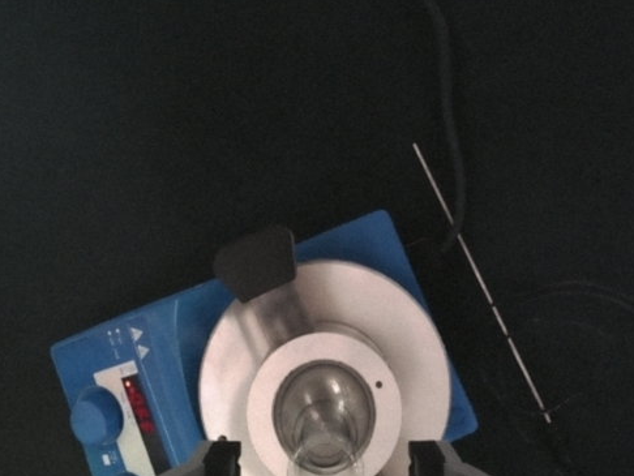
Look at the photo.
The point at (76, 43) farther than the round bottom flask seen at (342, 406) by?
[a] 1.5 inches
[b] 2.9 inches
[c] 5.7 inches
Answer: [c] 5.7 inches
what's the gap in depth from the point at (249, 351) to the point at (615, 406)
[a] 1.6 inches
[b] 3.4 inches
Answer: [b] 3.4 inches
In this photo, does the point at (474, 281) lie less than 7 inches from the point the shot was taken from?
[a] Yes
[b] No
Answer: [b] No
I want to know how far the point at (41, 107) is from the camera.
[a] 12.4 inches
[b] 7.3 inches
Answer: [a] 12.4 inches
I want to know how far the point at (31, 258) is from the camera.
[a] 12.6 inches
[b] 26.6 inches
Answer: [a] 12.6 inches
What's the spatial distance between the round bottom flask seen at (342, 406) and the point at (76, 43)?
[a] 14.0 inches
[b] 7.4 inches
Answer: [a] 14.0 inches
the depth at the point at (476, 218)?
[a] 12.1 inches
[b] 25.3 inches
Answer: [a] 12.1 inches
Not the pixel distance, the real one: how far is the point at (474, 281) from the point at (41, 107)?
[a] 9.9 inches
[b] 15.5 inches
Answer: [b] 15.5 inches
